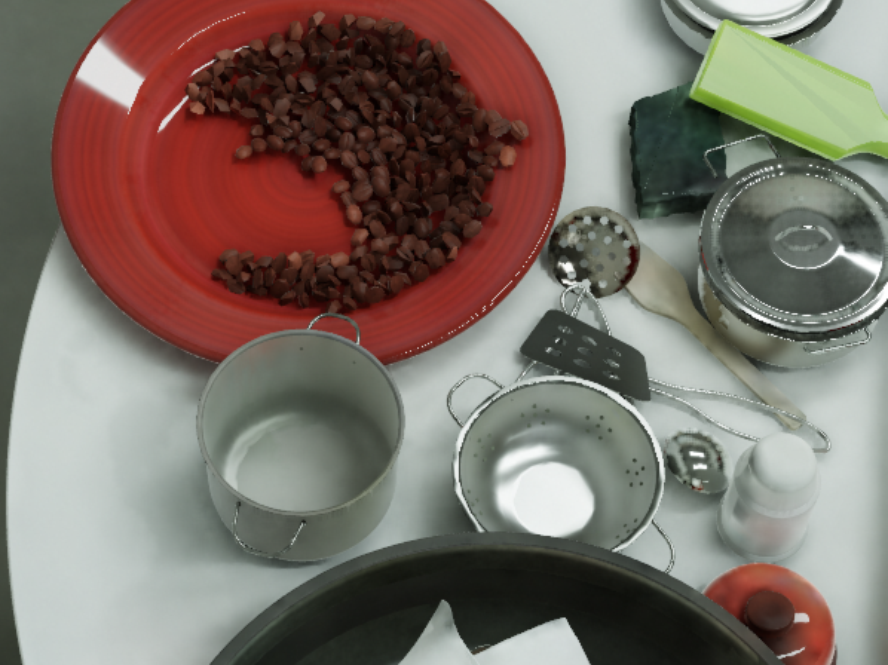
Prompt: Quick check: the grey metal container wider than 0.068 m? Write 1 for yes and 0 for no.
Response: 1

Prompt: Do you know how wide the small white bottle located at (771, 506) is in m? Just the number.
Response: 0.04

